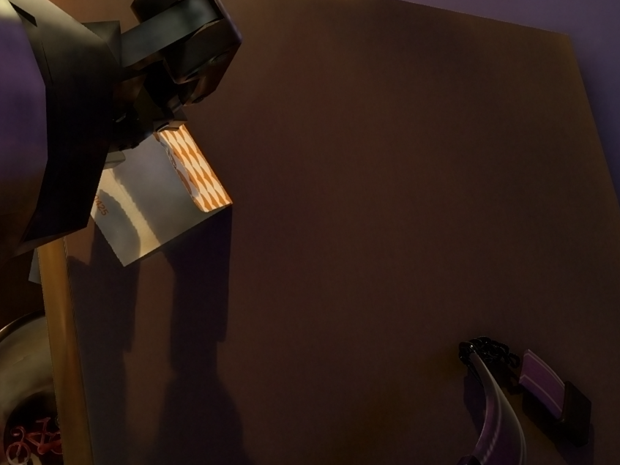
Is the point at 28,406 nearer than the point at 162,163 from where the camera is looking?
No

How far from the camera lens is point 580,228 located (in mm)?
557

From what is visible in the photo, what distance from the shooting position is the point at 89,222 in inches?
13.89

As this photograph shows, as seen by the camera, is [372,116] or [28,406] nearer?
[372,116]

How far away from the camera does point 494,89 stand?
55.1cm

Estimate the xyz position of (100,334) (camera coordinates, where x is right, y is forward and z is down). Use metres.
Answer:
(-0.086, 0.339, 0.042)

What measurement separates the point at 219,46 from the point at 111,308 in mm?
147

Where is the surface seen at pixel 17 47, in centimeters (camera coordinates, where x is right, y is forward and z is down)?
(-5.4, 15.3, -3.4)

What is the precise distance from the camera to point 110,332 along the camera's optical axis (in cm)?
34.2

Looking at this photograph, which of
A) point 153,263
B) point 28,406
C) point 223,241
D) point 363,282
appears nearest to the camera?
point 153,263

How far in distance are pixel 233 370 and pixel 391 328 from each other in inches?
3.92

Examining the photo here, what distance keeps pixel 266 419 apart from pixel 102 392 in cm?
7.8

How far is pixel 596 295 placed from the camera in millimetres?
544

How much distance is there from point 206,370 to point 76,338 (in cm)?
6.0

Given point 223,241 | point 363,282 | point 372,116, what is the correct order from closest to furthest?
point 223,241 → point 363,282 → point 372,116

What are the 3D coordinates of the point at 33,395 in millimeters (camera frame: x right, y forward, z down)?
(-233, 687, 137)

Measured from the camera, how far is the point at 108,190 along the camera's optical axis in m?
0.362

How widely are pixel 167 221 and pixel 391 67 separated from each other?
192mm

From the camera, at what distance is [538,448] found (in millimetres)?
468

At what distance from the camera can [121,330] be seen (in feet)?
1.132

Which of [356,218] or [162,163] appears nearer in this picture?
[162,163]

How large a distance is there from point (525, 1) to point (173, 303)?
0.454 meters

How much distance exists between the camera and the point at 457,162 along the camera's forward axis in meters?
0.506
